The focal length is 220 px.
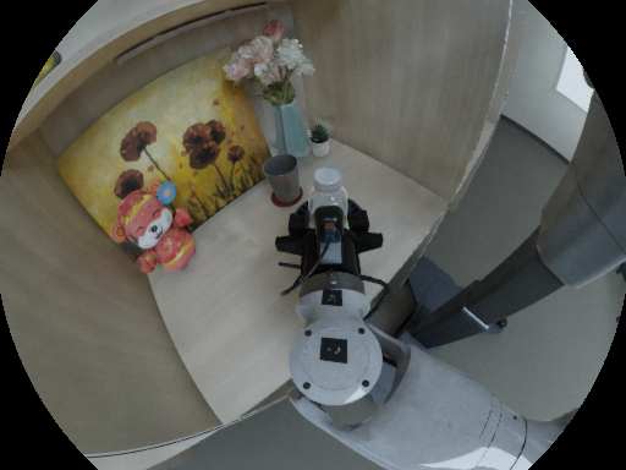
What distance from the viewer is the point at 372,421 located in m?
0.116

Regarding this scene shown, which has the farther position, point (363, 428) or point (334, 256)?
point (334, 256)

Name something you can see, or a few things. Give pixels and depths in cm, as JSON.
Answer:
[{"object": "red plush toy", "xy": [157, 235], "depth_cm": 39.2}, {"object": "grey mug", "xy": [283, 165], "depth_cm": 55.2}, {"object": "small potted succulent", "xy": [320, 135], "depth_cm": 60.5}, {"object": "light blue vase", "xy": [285, 132], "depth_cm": 55.4}]

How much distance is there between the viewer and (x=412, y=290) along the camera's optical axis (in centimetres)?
107.9

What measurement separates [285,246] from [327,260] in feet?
0.288

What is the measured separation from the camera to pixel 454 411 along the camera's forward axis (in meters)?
0.099

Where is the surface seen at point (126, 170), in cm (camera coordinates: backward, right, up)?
(-36.3, -43.3, 14.9)

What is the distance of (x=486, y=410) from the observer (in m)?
0.090

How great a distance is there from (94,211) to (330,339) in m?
0.584

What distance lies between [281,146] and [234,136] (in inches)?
5.82

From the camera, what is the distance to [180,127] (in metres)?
0.409

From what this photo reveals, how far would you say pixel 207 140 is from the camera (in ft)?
1.541

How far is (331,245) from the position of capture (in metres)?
0.232

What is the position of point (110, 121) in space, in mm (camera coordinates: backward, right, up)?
(-284, -440, 246)

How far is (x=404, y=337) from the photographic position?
88.1 centimetres

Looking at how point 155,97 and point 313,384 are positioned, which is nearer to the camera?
point 313,384

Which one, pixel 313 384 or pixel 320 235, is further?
pixel 320 235

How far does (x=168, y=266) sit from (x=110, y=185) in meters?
0.247
